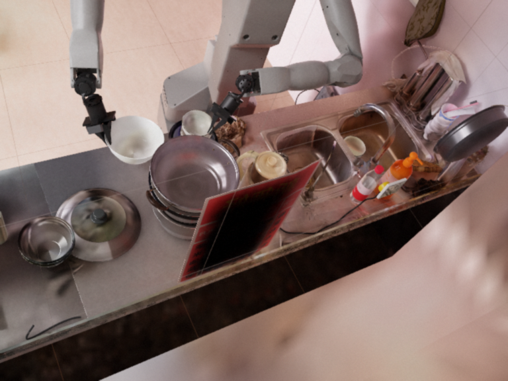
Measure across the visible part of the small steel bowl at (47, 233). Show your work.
Physical size ~ 16.0 cm
Edge pixels: (18, 240), (74, 240)
Apparent size = 74 - 18 = 56 px
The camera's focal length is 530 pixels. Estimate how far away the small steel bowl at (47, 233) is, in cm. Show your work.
Depth = focal length * physical size / apparent size = 530 * 16.0 / 56 = 151.4 cm
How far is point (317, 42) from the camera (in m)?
3.031
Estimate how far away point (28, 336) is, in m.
1.524
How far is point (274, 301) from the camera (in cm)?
263.3
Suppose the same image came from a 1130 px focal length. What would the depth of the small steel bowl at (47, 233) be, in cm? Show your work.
Depth = focal length * physical size / apparent size = 1130 * 16.0 / 56 = 322.9 cm
